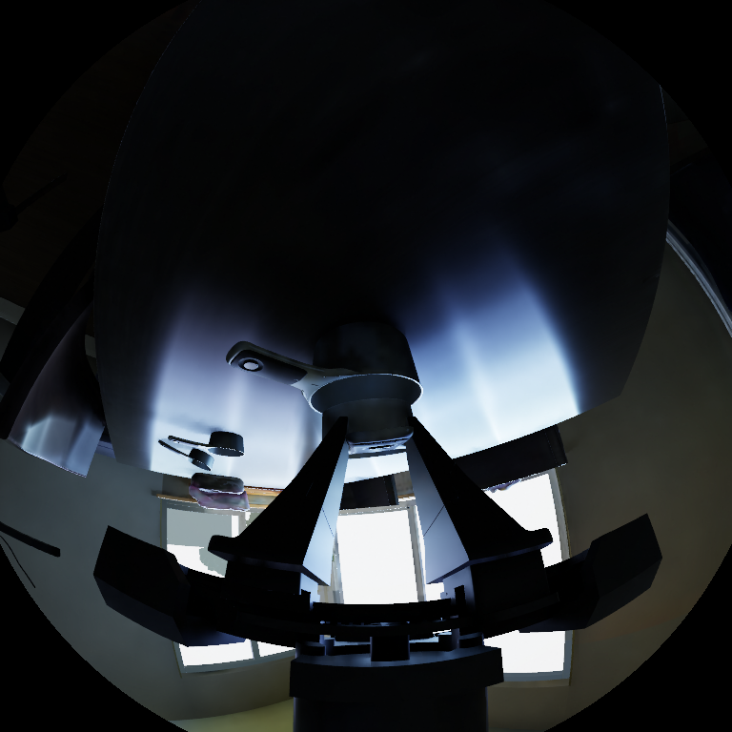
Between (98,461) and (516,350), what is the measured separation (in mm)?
1869

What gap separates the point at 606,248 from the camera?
140 millimetres

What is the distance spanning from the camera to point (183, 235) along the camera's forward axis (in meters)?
0.117

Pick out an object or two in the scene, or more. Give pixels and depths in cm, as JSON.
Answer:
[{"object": "largest silver measuring cup", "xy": [376, 347], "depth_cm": 18.6}]

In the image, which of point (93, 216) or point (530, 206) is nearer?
point (530, 206)

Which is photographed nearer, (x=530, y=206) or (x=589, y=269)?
(x=530, y=206)

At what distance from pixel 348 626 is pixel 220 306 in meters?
0.186

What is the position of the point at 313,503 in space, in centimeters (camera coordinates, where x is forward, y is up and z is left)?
(7.4, -4.0, 1.5)

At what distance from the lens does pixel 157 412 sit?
319mm

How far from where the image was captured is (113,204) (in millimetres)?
85

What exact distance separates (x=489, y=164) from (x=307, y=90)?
0.288 ft

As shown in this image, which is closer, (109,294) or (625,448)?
(109,294)

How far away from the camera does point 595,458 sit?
2.797 ft

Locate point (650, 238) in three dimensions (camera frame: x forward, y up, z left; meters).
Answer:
(0.123, 0.102, -0.227)

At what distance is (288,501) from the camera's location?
0.241 ft

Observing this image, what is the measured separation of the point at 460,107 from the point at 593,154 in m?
0.082

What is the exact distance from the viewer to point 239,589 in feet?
0.198

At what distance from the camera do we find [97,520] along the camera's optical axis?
0.832m
